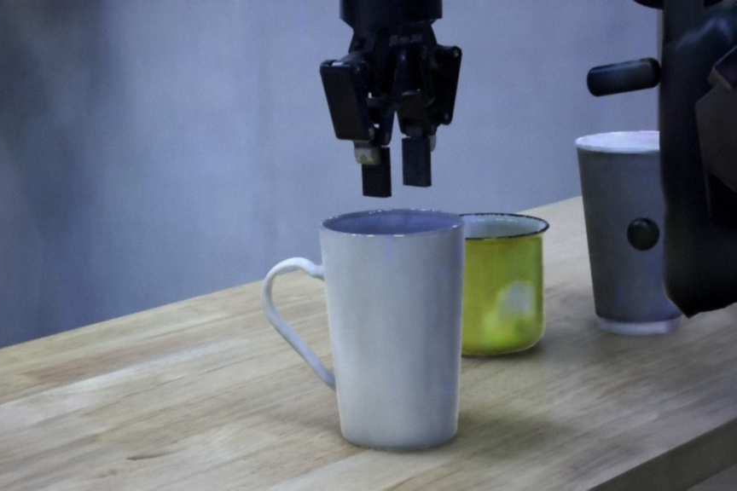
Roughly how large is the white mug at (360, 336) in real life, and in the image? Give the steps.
Actual size ≈ 14.1 cm
Edges: (357, 444), (365, 210)
Apparent size = √((365 - 357)² + (444 - 210)²) = 234 px
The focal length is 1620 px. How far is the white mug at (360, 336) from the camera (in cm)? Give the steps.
Distance from the camera = focal length · actual size / apparent size = 1620 · 14.1 / 234 = 97.6 cm
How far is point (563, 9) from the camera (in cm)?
281.7
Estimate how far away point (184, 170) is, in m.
2.44
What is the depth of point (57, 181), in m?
2.66
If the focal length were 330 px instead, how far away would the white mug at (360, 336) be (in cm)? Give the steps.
Distance from the camera = focal length · actual size / apparent size = 330 · 14.1 / 234 = 19.9 cm
